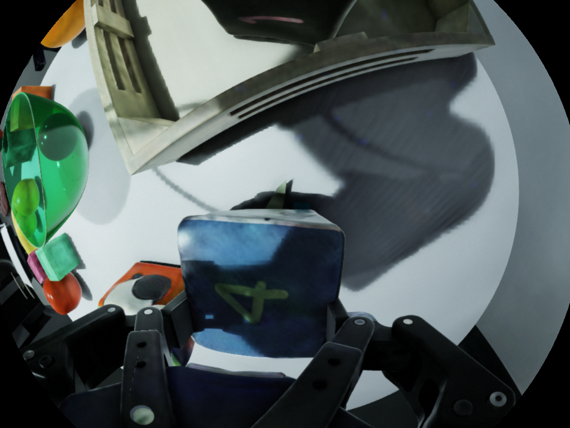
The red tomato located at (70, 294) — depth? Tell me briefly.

Roughly 183 mm.

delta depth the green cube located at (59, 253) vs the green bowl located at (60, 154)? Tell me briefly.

Around 78 mm deeper.

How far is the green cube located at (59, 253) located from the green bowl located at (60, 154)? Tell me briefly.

It's about 200 mm.

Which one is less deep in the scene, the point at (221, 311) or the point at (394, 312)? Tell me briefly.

The point at (221, 311) is in front.

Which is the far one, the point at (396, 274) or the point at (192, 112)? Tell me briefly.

Probably the point at (396, 274).

